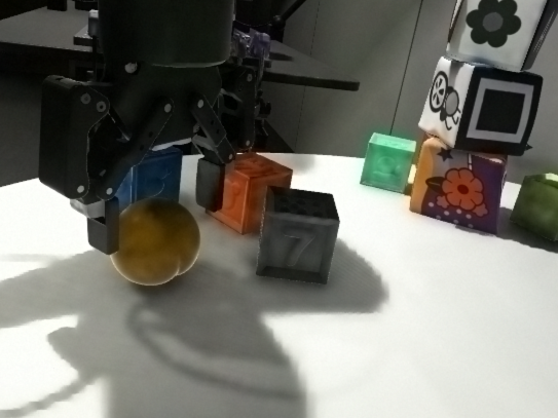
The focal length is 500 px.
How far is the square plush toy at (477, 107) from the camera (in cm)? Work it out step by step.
True size ~ 10.8 cm
Edges: (427, 98), (535, 118)
Size in the image = sqrt((535 - 427)**2 + (118 - 98)**2) = 110 px
Distance from the camera = focal length * true size / size in the image = 500 * 10.8 / 110 = 49.1 cm
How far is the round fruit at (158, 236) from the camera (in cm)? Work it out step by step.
True size ~ 5.9 cm
Edges: (147, 285), (167, 198)
Size in the image = sqrt((167 - 147)**2 + (285 - 198)**2) = 89 px
Distance from the camera = focal length * true size / size in the image = 500 * 5.9 / 89 = 33.1 cm
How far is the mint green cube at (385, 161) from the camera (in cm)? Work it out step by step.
True size ~ 5.4 cm
Edges: (365, 157), (410, 168)
Size in the image = sqrt((410 - 365)**2 + (168 - 157)**2) = 46 px
Distance from the camera = focal length * true size / size in the image = 500 * 5.4 / 46 = 58.7 cm
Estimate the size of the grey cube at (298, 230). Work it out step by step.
True size ~ 7.4 cm
Edges: (292, 280), (304, 190)
Size in the image = sqrt((304 - 292)**2 + (280 - 190)**2) = 91 px
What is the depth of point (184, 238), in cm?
32.4
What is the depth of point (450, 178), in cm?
51.1
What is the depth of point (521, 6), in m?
0.44
